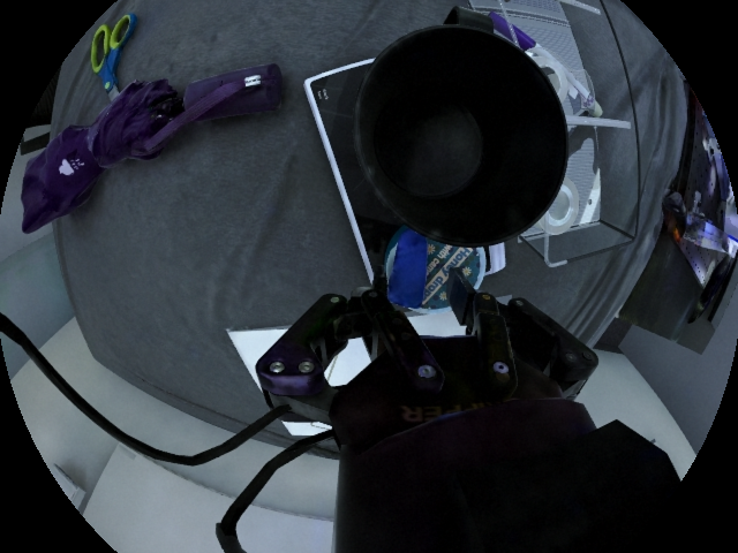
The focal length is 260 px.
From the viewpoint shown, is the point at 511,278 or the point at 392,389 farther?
the point at 511,278

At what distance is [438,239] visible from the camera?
0.087 metres

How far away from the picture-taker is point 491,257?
7.99 inches

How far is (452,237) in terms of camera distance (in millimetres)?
90

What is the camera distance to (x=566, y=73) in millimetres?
124

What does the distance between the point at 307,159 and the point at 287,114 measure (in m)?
0.042

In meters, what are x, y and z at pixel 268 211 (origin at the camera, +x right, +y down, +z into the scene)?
(-0.085, -0.055, 0.201)

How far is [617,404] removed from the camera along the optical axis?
26.71 inches

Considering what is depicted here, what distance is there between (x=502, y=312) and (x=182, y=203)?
0.277 metres

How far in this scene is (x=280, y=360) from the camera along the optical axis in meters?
0.081

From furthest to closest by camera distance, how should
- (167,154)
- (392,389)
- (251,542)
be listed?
(251,542)
(167,154)
(392,389)

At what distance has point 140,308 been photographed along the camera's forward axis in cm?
25.4

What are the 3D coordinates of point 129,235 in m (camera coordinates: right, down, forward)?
(-0.283, -0.048, 0.209)

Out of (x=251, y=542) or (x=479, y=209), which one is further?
(x=251, y=542)

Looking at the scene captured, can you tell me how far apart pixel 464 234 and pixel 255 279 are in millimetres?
203

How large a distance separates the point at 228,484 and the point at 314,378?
1.424ft

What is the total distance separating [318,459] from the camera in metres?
0.389
